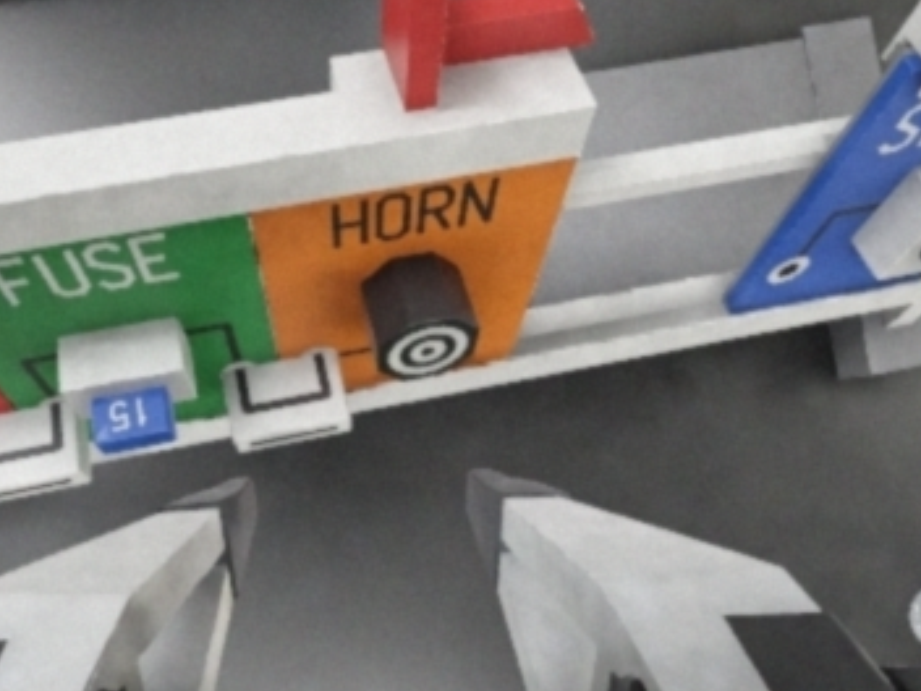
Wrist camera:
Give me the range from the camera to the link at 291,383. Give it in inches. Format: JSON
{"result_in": 8.4}
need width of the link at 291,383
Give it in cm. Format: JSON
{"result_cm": 2.5}
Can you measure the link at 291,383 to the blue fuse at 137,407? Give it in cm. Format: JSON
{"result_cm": 4.9}
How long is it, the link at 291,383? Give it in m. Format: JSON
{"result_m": 0.036}
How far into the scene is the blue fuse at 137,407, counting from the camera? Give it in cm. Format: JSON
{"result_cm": 18.3}
